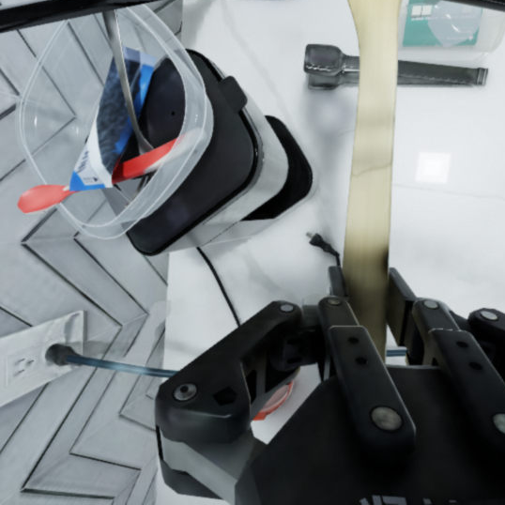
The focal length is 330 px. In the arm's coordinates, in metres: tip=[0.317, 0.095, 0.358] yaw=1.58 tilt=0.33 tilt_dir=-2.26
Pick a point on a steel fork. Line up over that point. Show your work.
Steel fork: pixel (110, 19)
Spot straight below the gripper: (377, 233)
Offset right in the picture ≈ -0.193 m
Offset up in the picture ≈ 0.174 m
Picture right, in the arm's axes = (cos(yaw), sin(yaw)) = (cos(1.58), sin(1.58)) = (-0.009, 1.000)
Picture up, in the arm's axes = (-sin(yaw), cos(yaw)) = (-1.000, -0.009)
Move = offset right × picture right + offset up × picture up = -0.193 × (-0.009, 1.000) + 0.174 × (-1.000, -0.009) = (-0.172, -0.195) m
Goal = tip + move = (0.317, 0.095) + (-0.172, -0.195) = (0.145, -0.100) m
Distance to move = √((-0.172)² + (-0.195)²) = 0.260 m
Lined up already (within 0.02 m)? 0.260 ≥ 0.02, so no
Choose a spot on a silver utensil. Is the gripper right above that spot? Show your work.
Silver utensil: pixel (327, 78)
Spot straight below the gripper: (377, 233)
Offset right in the picture ≈ -0.085 m
Offset up in the picture ≈ 0.232 m
Picture right, in the arm's axes = (cos(yaw), sin(yaw)) = (cos(1.58), sin(1.58)) = (-0.009, 1.000)
Picture up, in the arm's axes = (-sin(yaw), cos(yaw)) = (-1.000, -0.009)
Move = offset right × picture right + offset up × picture up = -0.085 × (-0.009, 1.000) + 0.232 × (-1.000, -0.009) = (-0.231, -0.087) m
Goal = tip + move = (0.317, 0.095) + (-0.231, -0.087) = (0.086, 0.008) m
Distance to move = √((-0.231)² + (-0.087)²) = 0.247 m
Lined up (within 0.02 m)? 0.247 ≥ 0.02, so no
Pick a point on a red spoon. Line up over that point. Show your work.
Red spoon: pixel (53, 194)
Spot straight below the gripper: (377, 233)
Offset right in the picture ≈ -0.253 m
Offset up in the picture ≈ 0.042 m
Picture right, in the arm's axes = (cos(yaw), sin(yaw)) = (cos(1.58), sin(1.58)) = (-0.009, 1.000)
Picture up, in the arm's axes = (-sin(yaw), cos(yaw)) = (-1.000, -0.009)
Move = offset right × picture right + offset up × picture up = -0.253 × (-0.009, 1.000) + 0.042 × (-1.000, -0.009) = (-0.040, -0.253) m
Goal = tip + move = (0.317, 0.095) + (-0.040, -0.253) = (0.277, -0.158) m
Distance to move = √((-0.040)² + (-0.253)²) = 0.256 m
Lined up already (within 0.02 m)? 0.256 ≥ 0.02, so no
